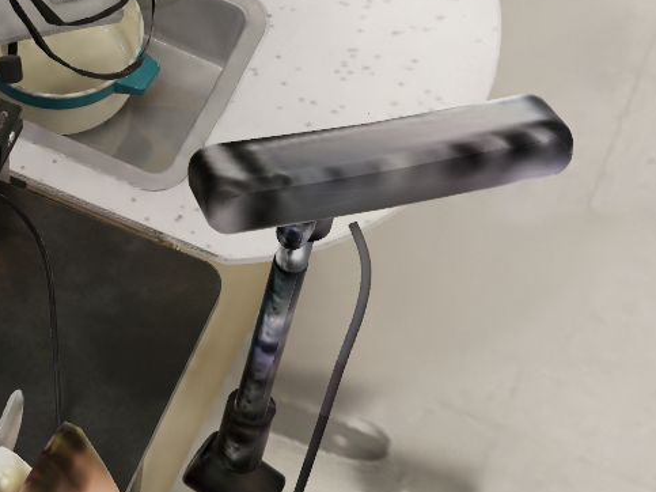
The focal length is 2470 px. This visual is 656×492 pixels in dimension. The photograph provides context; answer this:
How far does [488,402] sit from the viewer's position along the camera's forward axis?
230.1 cm

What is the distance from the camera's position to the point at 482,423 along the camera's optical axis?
2289mm

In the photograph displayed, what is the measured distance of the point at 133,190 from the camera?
170.8 cm

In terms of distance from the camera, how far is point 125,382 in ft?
4.85

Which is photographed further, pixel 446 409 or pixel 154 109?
pixel 446 409

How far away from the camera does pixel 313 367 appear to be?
2298 mm

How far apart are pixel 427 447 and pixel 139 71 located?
24.91 inches

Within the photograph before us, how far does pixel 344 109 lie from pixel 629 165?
2.462 feet

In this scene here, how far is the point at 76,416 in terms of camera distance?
1.46m

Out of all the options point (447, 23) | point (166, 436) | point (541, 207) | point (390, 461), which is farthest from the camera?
point (541, 207)

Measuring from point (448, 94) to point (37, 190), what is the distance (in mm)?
304

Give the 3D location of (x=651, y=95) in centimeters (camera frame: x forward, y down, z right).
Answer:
(250.1, -15.2, 32.7)

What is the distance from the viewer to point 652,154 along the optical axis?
2.46 m

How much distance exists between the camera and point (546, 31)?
8.290 feet

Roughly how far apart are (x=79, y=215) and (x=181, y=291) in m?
0.08

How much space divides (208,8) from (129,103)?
0.09 metres

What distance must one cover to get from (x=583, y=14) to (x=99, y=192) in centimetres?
96.0

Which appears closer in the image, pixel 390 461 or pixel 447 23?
pixel 447 23

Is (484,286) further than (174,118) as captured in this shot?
Yes

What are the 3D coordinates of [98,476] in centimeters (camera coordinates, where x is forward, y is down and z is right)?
(129.0, 12.0, -12.0)

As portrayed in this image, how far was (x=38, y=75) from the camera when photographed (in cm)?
181.9

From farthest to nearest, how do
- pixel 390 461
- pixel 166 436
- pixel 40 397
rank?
pixel 390 461 → pixel 166 436 → pixel 40 397

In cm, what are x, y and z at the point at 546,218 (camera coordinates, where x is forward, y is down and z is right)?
(241.2, -2.7, 21.3)
